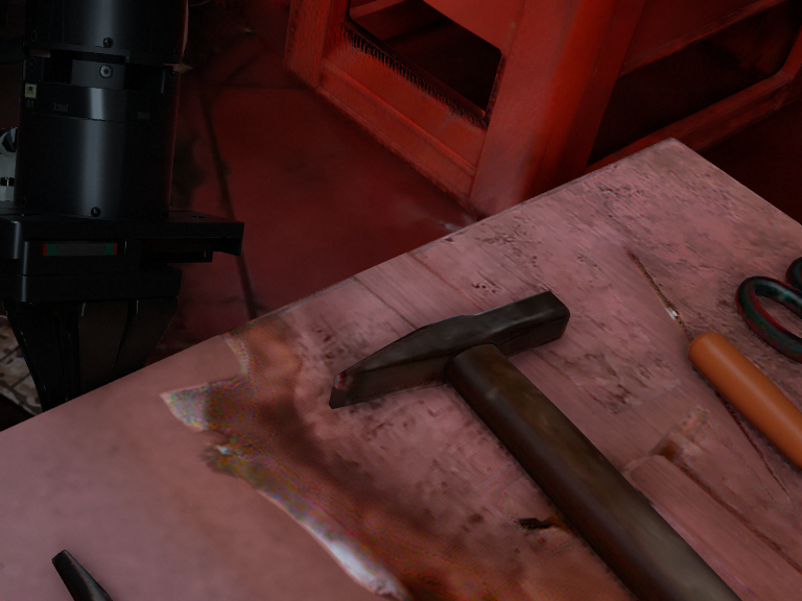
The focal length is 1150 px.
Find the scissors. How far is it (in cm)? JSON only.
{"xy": [753, 318], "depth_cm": 47.0}
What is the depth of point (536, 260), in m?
0.492
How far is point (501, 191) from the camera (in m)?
0.839
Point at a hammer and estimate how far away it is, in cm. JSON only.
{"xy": [400, 368], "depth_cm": 41.7}
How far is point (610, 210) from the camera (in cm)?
52.3
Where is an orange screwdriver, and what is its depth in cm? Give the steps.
Pixel: (741, 371)
Edge pixels: (739, 413), (771, 380)
Apparent size = sqrt((771 - 739)^2 + (413 - 380)^2) = 46 px
Real size: about 1.7 cm
Distance = focal length * real size / apparent size = 1150 * 1.7 / 46 = 42.5 cm
